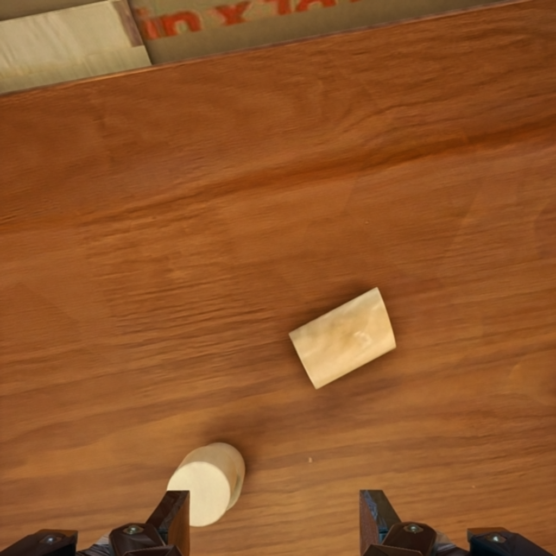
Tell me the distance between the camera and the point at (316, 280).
12.4 inches
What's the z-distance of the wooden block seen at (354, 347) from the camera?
11.1 inches
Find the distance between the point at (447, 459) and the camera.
12.1 inches
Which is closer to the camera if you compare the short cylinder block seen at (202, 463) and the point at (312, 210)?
The short cylinder block seen at (202, 463)
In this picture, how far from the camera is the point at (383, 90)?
12.6 inches
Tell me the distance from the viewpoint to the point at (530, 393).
12.2 inches
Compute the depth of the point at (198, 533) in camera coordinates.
12.1 inches
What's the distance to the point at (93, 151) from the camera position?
12.6 inches
